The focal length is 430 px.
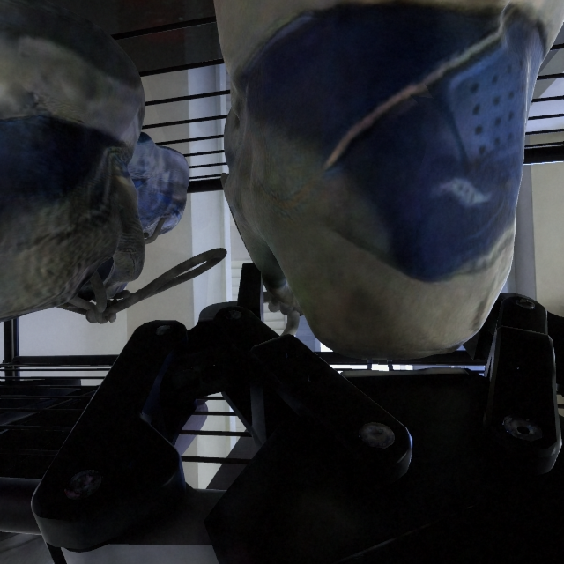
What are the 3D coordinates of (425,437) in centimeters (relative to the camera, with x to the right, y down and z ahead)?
(2.7, 2.9, 8.1)

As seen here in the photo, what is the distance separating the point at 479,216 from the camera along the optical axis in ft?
0.267

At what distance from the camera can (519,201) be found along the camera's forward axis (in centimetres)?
113.0

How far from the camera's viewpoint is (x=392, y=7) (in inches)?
3.00

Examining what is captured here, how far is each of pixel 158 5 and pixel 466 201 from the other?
384 millimetres

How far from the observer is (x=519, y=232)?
3.733 ft

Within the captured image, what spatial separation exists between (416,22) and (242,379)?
0.308ft

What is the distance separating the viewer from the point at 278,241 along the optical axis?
95 millimetres

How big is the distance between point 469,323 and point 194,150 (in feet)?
4.146

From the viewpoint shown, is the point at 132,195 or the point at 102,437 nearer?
the point at 102,437

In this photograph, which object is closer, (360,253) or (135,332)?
(360,253)

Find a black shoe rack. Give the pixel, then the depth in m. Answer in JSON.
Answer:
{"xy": [11, 337], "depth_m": 0.469}

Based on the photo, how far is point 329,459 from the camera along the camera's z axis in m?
0.077

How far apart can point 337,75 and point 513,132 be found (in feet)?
0.115

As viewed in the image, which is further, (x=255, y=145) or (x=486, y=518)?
(x=255, y=145)

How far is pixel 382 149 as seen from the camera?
75 millimetres

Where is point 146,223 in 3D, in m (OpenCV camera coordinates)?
(-0.089, -0.039, 0.283)

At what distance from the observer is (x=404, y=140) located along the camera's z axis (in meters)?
0.075
